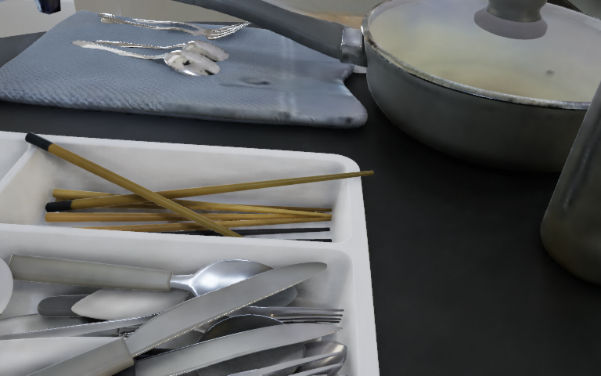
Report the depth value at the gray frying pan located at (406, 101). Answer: 17.6 inches.
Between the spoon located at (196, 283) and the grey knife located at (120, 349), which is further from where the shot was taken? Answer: The spoon.
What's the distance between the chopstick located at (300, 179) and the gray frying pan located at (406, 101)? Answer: 5.8 inches.
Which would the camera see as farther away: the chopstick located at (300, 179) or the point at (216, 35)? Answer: The point at (216, 35).
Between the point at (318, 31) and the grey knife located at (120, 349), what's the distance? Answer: 14.1 inches.
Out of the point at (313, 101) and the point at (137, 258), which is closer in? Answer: The point at (137, 258).
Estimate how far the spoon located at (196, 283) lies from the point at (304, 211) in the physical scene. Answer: 4.5 inches.
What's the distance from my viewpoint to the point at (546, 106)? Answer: 15.3 inches.
